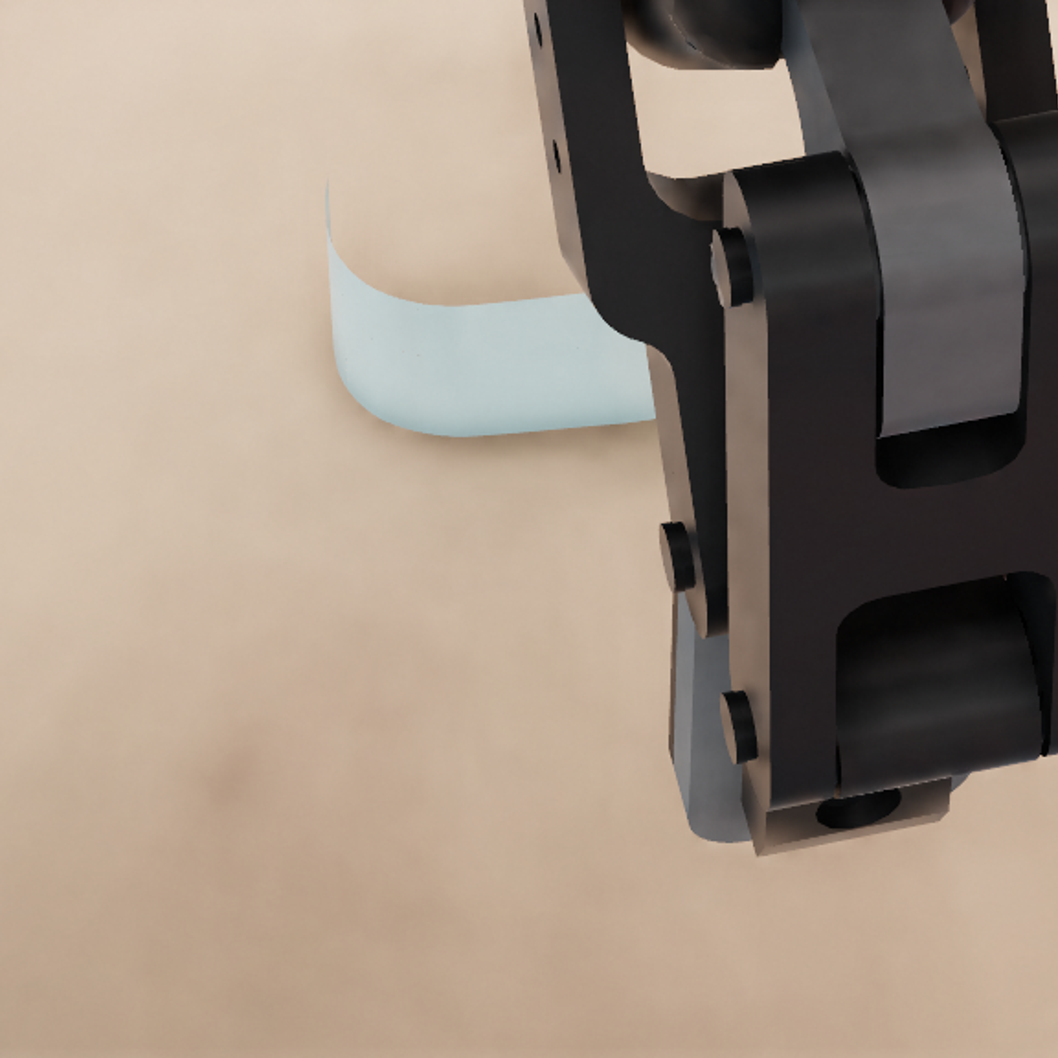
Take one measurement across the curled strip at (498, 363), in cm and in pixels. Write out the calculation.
Actual span ≈ 2.8 cm
Endpoints: (331, 288), (628, 422)
Span in pixels = √((628 - 331)² + (422 - 288)²) = 326 px
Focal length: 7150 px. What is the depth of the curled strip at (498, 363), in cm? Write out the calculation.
Distance from the camera = focal length × actual span / span in pixels = 7150 × 2.8 / 326 = 61.4 cm
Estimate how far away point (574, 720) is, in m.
0.577
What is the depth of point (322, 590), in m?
0.583
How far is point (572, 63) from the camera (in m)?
0.481
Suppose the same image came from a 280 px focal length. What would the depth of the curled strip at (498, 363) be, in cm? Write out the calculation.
Distance from the camera = focal length × actual span / span in pixels = 280 × 2.8 / 326 = 2.4 cm
